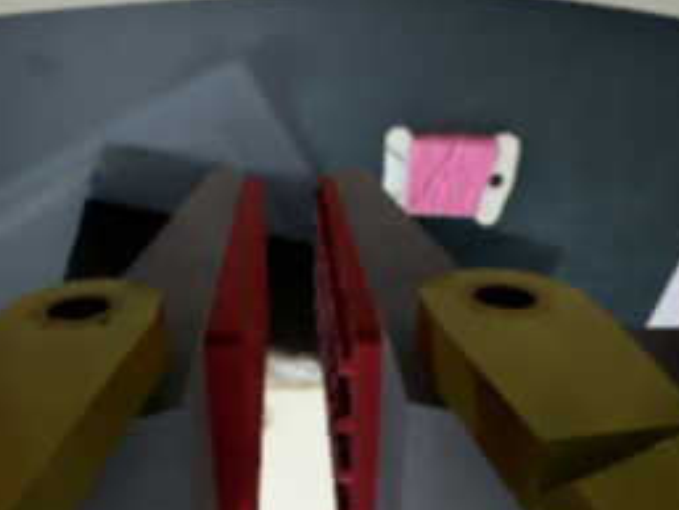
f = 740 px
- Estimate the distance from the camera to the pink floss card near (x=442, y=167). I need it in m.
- Around 0.226 metres
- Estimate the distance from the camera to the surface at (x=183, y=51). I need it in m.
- Around 0.198 metres
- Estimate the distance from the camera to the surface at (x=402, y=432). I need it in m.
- Around 0.044 metres
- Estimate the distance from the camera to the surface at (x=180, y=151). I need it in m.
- Around 0.223 metres
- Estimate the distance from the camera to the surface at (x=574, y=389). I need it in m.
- Around 0.034 metres
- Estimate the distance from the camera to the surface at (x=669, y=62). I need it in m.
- Around 0.205 metres
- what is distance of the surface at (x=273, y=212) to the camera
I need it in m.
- Around 0.244 metres
